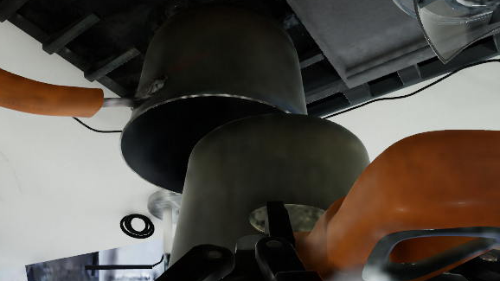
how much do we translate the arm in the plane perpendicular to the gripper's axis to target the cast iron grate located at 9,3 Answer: Approximately 25.3 centimeters left and 10.7 centimeters up.
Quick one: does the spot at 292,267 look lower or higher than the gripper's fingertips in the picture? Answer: The spot at 292,267 is lower in the picture.
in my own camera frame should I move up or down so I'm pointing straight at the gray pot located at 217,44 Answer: Move the hand up.
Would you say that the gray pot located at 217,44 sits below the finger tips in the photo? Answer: No.
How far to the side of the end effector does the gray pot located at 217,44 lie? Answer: From here, 4.6 centimeters left.
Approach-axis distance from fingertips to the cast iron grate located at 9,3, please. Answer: About 27.6 centimeters, forward only.
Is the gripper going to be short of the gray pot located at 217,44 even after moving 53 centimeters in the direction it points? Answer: no
